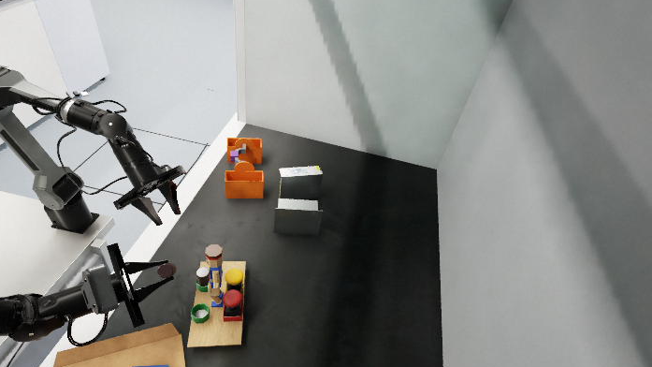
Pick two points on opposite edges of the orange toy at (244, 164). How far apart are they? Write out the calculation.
Actual span ≈ 20.0 cm
Edge pixels: (244, 137), (244, 198)
Apparent span = 198 - 137 = 61 px
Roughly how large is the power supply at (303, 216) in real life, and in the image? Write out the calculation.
Actual span ≈ 12.6 cm
Edge pixels: (275, 215), (321, 217)
Apparent span = √((321 - 275)² + (217 - 215)²) = 46 px
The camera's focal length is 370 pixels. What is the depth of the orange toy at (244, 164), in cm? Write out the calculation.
Distance from the camera = focal length · actual span / apparent span = 370 · 20.0 / 61 = 121.3 cm
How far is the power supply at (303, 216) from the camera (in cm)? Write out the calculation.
Distance from the camera = focal length · actual span / apparent span = 370 · 12.6 / 46 = 101.3 cm
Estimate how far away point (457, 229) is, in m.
0.971
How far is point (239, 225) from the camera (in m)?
1.038
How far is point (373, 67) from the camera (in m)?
1.169
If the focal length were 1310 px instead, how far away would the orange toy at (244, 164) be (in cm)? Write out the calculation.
Distance from the camera = focal length · actual span / apparent span = 1310 · 20.0 / 61 = 429.5 cm
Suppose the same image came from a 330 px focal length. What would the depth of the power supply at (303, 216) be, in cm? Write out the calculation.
Distance from the camera = focal length · actual span / apparent span = 330 · 12.6 / 46 = 90.4 cm
